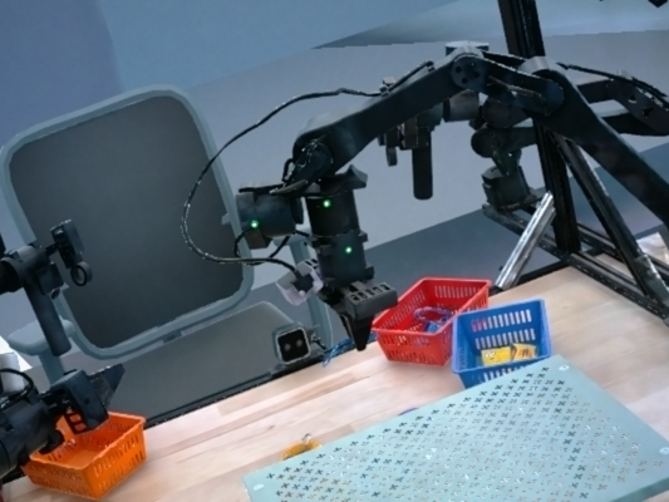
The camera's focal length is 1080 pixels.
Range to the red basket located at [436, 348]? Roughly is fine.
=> I'd say 1.4 m.
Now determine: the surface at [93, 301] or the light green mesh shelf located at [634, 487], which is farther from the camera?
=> Looks like the surface at [93, 301].
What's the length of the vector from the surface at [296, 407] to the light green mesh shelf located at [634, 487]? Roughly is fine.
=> approx 0.6 m
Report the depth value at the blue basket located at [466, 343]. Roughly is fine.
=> It's roughly 1.4 m from the lens.
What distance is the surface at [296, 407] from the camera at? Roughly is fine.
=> 1.4 m.
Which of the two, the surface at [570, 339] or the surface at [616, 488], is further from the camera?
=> The surface at [570, 339] is more distant.
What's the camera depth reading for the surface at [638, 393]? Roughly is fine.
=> Approximately 1.2 m.
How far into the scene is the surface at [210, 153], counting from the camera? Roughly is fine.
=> Roughly 2.5 m.
